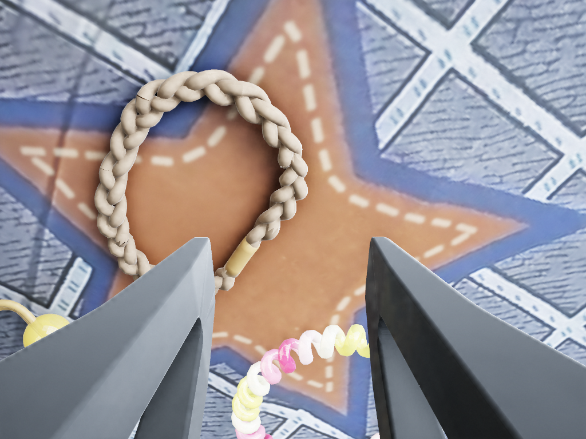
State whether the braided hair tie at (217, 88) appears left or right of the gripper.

Left.

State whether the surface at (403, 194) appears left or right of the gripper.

Right.

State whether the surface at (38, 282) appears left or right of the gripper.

Left.

